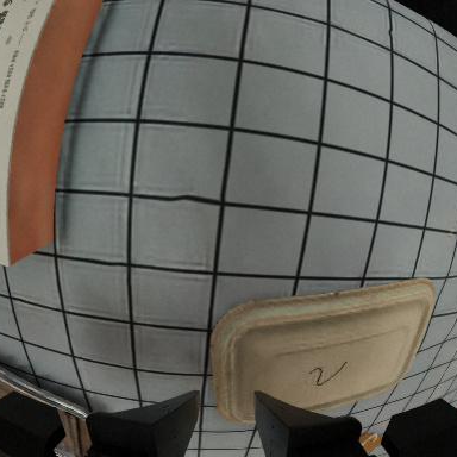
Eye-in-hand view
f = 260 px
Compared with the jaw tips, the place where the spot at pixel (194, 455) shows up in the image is lower.
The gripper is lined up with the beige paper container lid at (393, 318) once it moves 117 mm right and 40 mm up.
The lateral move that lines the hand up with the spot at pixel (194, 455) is 35 mm left.
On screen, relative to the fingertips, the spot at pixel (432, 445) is lower.
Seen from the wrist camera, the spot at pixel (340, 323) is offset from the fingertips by 73 mm right.
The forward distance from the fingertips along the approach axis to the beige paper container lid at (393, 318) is 14 mm.
